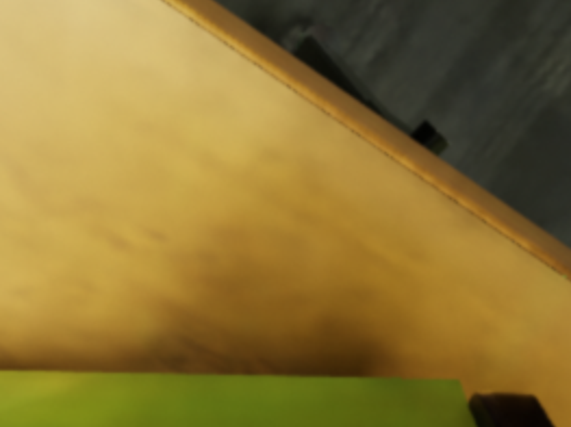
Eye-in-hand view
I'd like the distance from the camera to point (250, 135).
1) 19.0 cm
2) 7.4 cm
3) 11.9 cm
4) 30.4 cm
3) 11.9 cm
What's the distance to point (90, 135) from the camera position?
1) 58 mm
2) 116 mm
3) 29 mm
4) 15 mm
2) 116 mm
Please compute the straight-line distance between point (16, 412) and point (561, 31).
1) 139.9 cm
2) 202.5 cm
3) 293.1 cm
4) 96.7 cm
4) 96.7 cm
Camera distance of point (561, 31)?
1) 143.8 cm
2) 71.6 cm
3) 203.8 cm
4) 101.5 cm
4) 101.5 cm
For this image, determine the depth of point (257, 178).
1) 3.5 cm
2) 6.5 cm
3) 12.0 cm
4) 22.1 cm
3) 12.0 cm
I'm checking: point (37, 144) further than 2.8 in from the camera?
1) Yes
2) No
1) Yes
